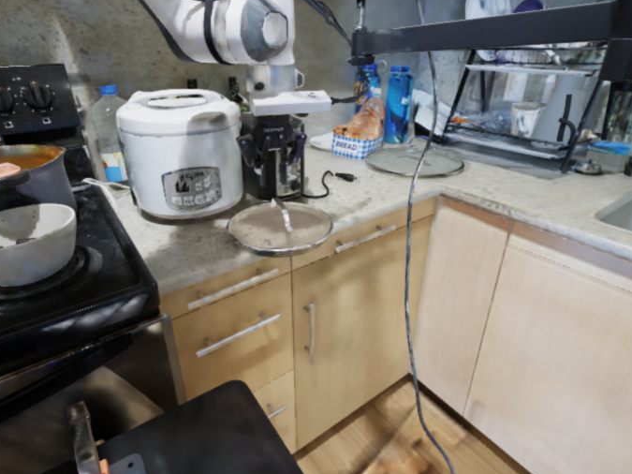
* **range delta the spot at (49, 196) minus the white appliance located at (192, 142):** -10.1 cm
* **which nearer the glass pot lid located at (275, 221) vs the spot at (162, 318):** the spot at (162, 318)
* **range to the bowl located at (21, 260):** 47.2 cm
